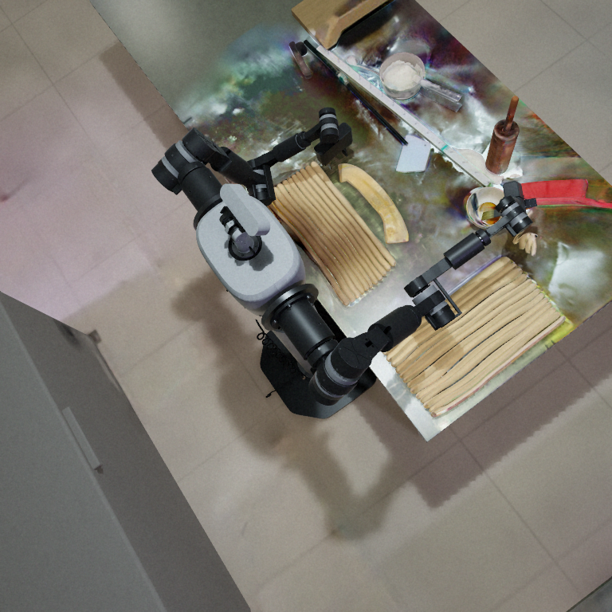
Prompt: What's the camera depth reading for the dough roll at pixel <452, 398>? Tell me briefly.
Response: About 2.0 meters.

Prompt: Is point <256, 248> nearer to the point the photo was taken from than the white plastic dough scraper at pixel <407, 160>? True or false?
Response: true

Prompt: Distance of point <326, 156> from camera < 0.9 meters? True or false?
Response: false

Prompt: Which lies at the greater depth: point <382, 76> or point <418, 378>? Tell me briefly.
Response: Point <382, 76> is the farther one.

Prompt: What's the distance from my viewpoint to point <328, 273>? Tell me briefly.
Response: 2.2 meters, roughly.

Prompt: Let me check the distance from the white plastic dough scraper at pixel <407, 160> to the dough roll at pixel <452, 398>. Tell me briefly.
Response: That's roughly 0.9 meters.

